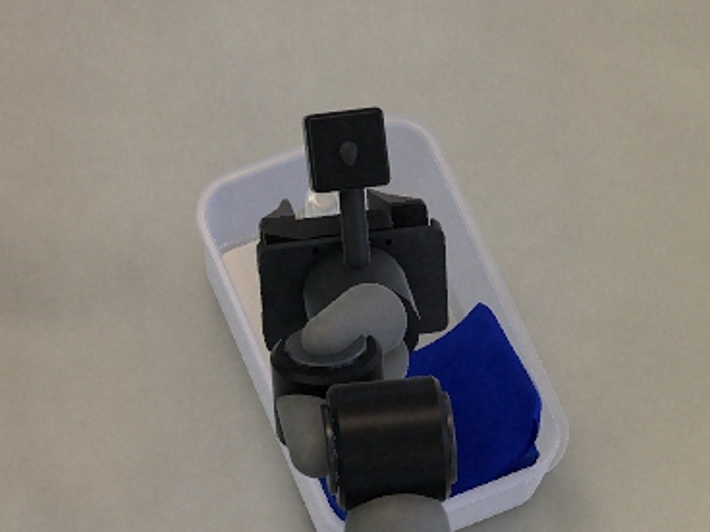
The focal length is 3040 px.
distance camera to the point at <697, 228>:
1.88m
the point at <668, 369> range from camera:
1.85m
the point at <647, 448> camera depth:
1.83m
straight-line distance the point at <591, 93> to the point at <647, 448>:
0.23m
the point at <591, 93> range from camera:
1.91m
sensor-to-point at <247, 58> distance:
1.90m
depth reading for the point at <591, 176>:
1.89m
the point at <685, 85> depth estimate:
1.91m
